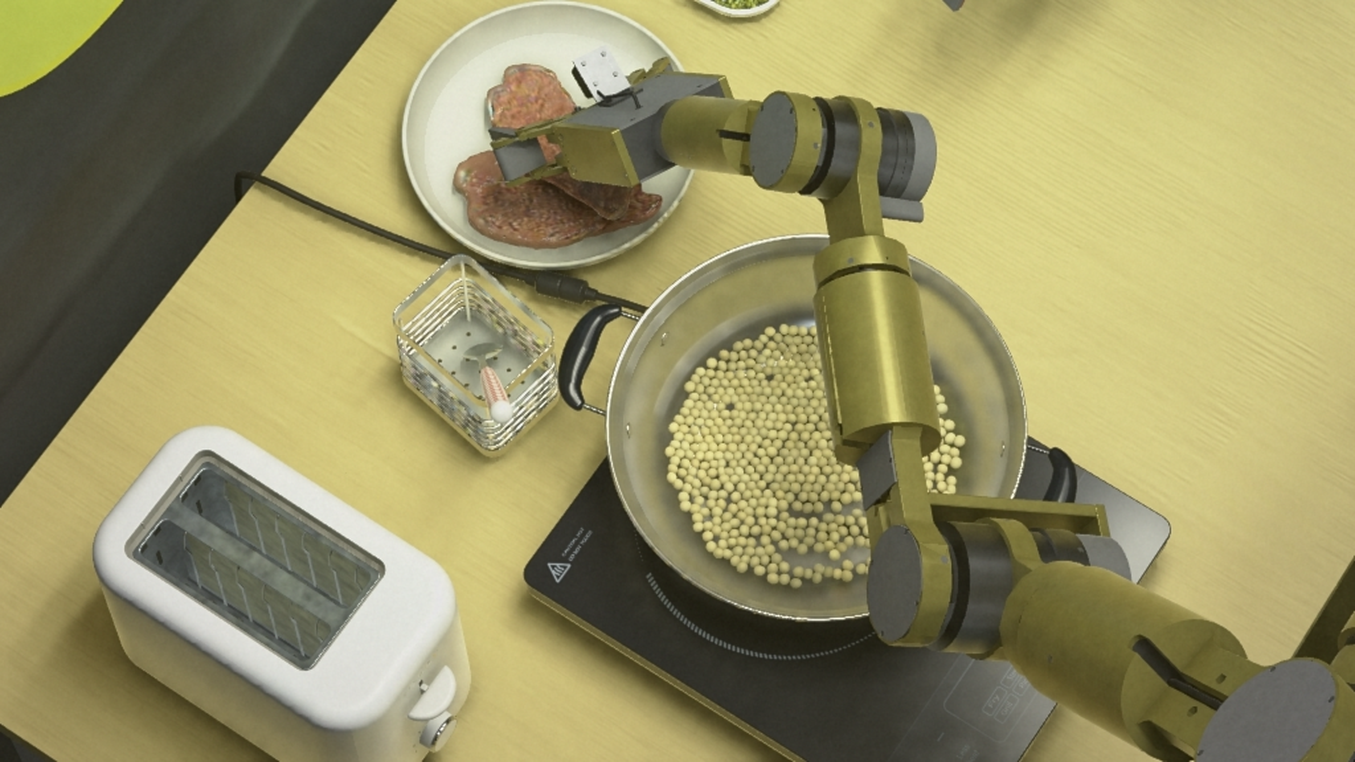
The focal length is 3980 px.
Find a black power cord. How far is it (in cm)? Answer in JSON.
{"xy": [565, 290], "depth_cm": 276.1}
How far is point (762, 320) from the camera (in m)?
2.706
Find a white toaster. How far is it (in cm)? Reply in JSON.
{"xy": [359, 635], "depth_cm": 251.3}
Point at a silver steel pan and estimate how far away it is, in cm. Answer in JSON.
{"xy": [733, 314], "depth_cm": 269.6}
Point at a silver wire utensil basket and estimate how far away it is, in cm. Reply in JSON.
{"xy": [417, 360], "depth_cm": 276.2}
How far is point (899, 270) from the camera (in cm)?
245.1
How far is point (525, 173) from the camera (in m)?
2.812
